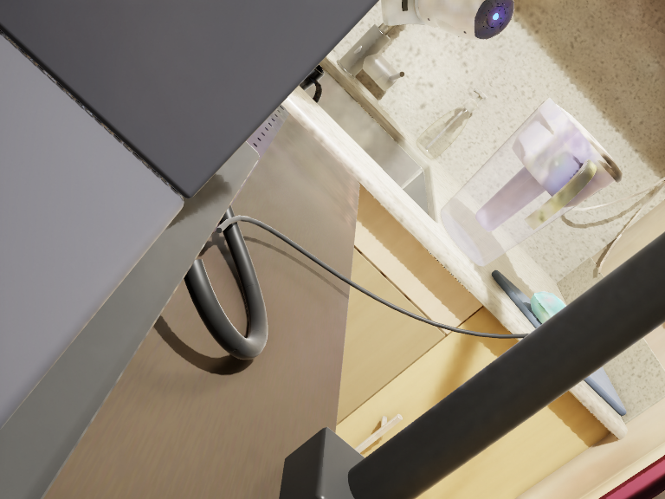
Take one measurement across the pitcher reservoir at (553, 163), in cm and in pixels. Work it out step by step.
Physical size ≈ 9.2 cm
Edge pixels: (536, 179), (584, 137)
Size in the image = √((584 - 536)² + (179 - 137)²) = 64 px
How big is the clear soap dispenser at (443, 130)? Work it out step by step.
Physical size ≈ 13.1 cm
Edge pixels: (422, 152), (466, 108)
Size in the image = √((466 - 422)² + (152 - 108)²) = 62 px
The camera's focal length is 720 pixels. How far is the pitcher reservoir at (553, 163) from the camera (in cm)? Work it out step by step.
Distance from the camera = focal length · physical size / size in the image = 720 · 9.2 / 64 = 103.5 cm
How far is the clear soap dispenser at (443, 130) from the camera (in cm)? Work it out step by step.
Distance from the camera = focal length · physical size / size in the image = 720 · 13.1 / 62 = 152.1 cm
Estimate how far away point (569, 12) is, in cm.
151.4
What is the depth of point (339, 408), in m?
1.24
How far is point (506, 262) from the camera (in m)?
1.41
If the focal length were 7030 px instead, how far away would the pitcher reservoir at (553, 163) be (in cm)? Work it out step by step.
Distance from the camera = focal length · physical size / size in the image = 7030 · 9.2 / 64 = 1010.6 cm
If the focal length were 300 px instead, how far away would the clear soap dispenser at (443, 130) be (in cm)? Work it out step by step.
Distance from the camera = focal length · physical size / size in the image = 300 · 13.1 / 62 = 63.4 cm
